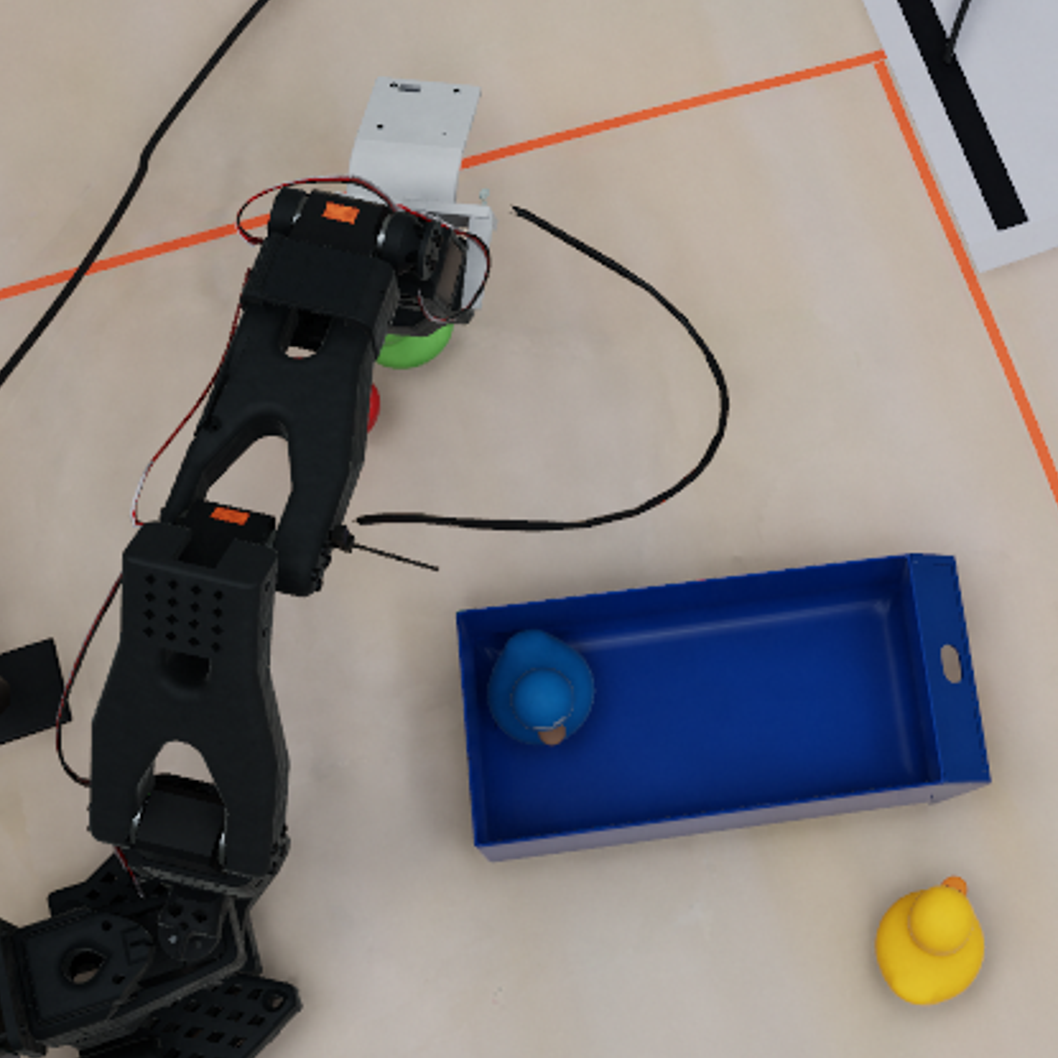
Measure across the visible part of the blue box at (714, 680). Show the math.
Physical size ≈ 10.5 cm
Endpoints: (701, 579), (734, 828)
Size in the image = √((734 - 701)² + (828 - 579)²) = 251 px
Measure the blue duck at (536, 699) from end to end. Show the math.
Physical size ≈ 4.5 cm
Endpoints: (517, 739), (565, 642)
Size in the image = √((565 - 517)² + (739 - 642)²) = 108 px
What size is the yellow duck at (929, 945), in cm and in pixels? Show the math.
Physical size ≈ 4.6 cm
Endpoints: (910, 892), (948, 998)
Size in the image = √((948 - 910)² + (998 - 892)²) = 113 px
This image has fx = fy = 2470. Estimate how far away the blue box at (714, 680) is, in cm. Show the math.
Distance = focal length · physical size / size in the image = 2470 · 10.5 / 251 = 103.3 cm
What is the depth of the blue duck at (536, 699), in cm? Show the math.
Distance = focal length · physical size / size in the image = 2470 · 4.5 / 108 = 102.9 cm
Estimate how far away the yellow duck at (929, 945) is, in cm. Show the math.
Distance = focal length · physical size / size in the image = 2470 · 4.6 / 113 = 100.5 cm
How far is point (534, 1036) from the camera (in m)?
1.024
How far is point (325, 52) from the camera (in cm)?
120.0
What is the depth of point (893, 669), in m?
1.090
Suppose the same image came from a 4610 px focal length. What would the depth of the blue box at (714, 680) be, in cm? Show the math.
Distance = focal length · physical size / size in the image = 4610 · 10.5 / 251 = 192.8 cm
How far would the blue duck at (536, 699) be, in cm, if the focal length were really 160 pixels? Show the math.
Distance = focal length · physical size / size in the image = 160 · 4.5 / 108 = 6.7 cm
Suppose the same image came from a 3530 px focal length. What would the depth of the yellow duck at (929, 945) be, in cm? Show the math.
Distance = focal length · physical size / size in the image = 3530 · 4.6 / 113 = 143.7 cm
